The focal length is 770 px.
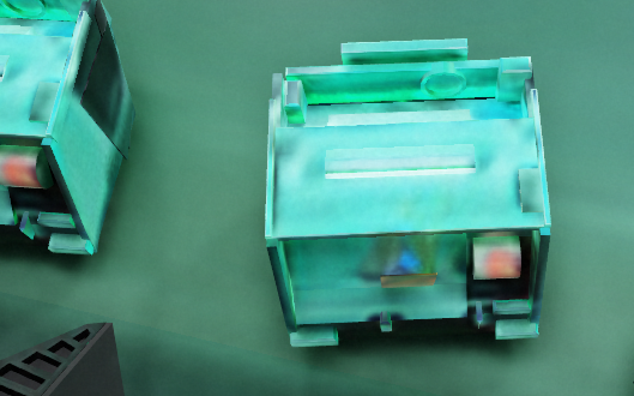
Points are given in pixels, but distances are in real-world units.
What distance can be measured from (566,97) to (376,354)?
0.355 feet

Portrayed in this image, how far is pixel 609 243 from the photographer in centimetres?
23.2

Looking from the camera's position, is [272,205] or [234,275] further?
[234,275]

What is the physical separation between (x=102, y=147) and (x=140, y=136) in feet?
0.079

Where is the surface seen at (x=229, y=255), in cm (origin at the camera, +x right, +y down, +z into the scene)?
(-2.7, 1.8, 24.8)

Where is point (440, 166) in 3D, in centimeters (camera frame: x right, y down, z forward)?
(3.2, -0.8, 20.0)

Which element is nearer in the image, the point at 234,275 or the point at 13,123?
the point at 13,123

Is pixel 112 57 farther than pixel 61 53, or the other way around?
pixel 112 57

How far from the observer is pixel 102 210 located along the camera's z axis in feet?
0.819

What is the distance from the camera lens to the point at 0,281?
255 millimetres

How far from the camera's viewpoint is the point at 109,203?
0.262 meters

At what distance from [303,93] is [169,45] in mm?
81

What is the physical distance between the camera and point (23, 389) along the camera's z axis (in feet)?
0.409

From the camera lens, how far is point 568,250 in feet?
0.764

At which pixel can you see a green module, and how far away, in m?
[421,239], 0.201 m

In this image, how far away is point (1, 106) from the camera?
0.226m

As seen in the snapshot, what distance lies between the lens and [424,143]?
20.4 cm

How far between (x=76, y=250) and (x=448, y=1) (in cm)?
15.0
